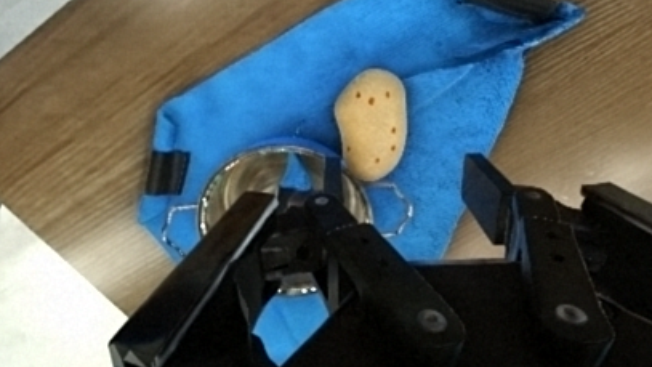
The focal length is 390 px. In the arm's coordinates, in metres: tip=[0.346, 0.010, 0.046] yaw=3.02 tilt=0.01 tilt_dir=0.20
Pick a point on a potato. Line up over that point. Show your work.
Potato: pixel (361, 125)
Spot straight below the gripper: (389, 142)
Error right in the picture ≈ -0.015 m
Error up in the picture ≈ 0.009 m
Picture right, in the arm's axes = (cos(yaw), sin(yaw)) = (cos(3.02), sin(3.02)) = (-0.993, 0.121)
Picture up, in the arm's axes = (-sin(yaw), cos(yaw)) = (-0.121, -0.993)
Move = error right × picture right + error up × picture up = -0.015 × (-0.993, 0.121) + 0.009 × (-0.121, -0.993) = (0.014, -0.011) m
Goal = tip + move = (0.346, 0.010) + (0.014, -0.011) = (0.360, -0.001) m
Distance to move = √(0.014² + (-0.011)²) = 0.018 m
Lined up already (within 0.02 m)? 0.018 < 0.02, so yes
